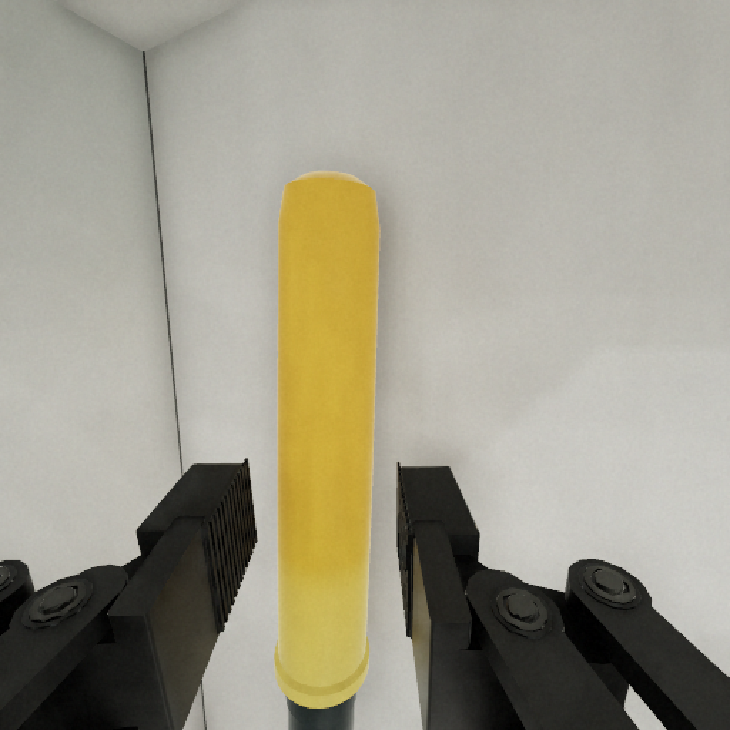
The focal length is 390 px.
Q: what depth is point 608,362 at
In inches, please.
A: 2.4 inches
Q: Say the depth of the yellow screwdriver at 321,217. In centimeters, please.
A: 6.0 centimeters
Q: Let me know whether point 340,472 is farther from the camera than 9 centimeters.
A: no
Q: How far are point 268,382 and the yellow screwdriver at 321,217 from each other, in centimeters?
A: 4.8 centimeters
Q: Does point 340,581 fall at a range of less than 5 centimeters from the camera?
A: no
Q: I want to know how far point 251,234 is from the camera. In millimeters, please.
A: 90 millimeters
